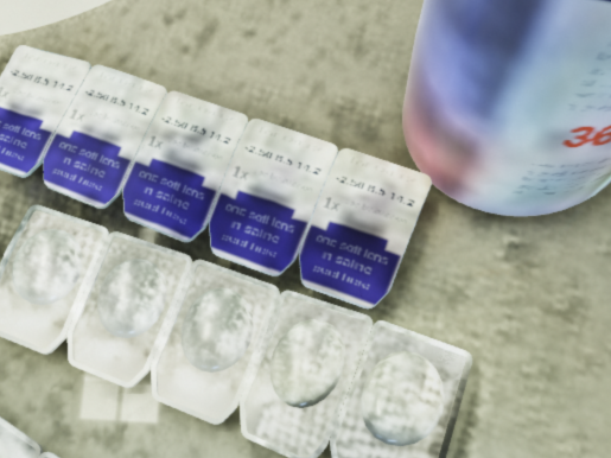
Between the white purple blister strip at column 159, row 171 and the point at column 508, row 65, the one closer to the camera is the point at column 508, row 65.
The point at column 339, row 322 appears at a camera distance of 20.9 cm.
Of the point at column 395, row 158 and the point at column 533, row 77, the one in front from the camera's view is the point at column 533, row 77.
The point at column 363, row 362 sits 20.2 cm from the camera.
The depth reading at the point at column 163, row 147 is 21.0 cm.
